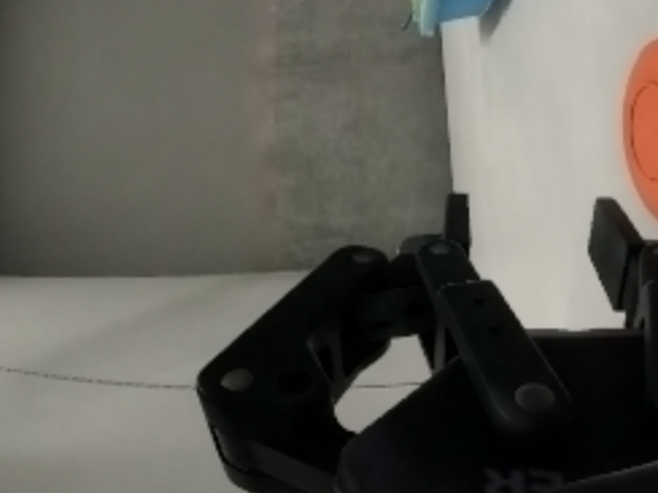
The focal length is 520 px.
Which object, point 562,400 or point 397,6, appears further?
point 397,6

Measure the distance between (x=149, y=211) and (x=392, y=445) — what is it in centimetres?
158.7

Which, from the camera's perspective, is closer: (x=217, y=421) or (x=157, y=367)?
(x=217, y=421)

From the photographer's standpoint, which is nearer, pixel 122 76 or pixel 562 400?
pixel 562 400

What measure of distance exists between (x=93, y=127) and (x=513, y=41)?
1434 mm

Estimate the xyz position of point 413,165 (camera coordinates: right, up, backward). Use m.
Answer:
(0.236, 0.226, -1.413)

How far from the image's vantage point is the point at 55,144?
1578mm

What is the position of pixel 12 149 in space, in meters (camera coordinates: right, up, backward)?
(-1.159, 0.287, -1.612)

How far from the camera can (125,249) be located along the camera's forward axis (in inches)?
62.15

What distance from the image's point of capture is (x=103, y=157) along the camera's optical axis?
1554mm

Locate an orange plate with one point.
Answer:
[656,144]

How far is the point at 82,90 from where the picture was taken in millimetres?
1541

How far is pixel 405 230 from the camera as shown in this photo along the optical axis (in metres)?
1.44

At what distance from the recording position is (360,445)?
0.245ft

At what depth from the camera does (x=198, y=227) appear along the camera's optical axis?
153.0cm

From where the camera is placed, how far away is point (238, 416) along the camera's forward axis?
0.269 ft

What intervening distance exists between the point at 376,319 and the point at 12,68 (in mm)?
1980
